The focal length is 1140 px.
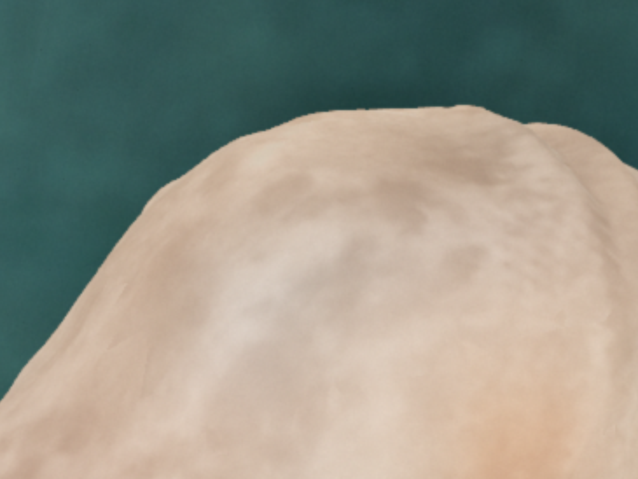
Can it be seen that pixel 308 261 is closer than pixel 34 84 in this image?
Yes

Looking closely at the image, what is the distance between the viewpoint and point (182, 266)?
15.3cm

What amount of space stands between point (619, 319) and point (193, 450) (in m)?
0.060

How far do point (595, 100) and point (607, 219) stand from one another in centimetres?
6.5

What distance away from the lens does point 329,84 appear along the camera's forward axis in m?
0.225

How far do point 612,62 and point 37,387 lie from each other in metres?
0.127

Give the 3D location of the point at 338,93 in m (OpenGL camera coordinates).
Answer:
(0.004, 0.029, -0.226)

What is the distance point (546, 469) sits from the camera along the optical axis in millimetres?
149

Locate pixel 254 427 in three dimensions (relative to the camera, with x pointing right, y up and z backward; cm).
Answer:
(-0.8, -2.4, -14.3)

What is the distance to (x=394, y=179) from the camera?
15.5 centimetres

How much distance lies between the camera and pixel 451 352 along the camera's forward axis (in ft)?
0.473

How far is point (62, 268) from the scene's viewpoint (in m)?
0.234

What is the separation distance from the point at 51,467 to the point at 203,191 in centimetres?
4.3

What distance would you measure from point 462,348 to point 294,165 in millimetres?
34

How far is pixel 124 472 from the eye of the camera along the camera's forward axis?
149 millimetres

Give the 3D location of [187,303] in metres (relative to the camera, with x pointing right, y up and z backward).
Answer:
(-0.017, -0.008, -0.150)

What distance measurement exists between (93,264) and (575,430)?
4.62 inches

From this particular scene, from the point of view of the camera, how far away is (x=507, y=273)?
15.0 cm

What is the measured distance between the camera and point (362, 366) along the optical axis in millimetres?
142
